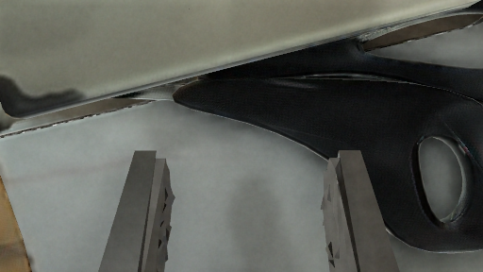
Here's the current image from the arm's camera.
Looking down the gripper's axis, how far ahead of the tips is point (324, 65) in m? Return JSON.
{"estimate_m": 0.043}
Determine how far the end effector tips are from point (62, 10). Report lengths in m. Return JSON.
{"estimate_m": 0.050}
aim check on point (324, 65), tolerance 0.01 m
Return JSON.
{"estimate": false}
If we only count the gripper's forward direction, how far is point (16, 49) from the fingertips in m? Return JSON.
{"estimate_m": 0.012}
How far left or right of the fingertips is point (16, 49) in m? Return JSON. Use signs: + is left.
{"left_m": 0.045}
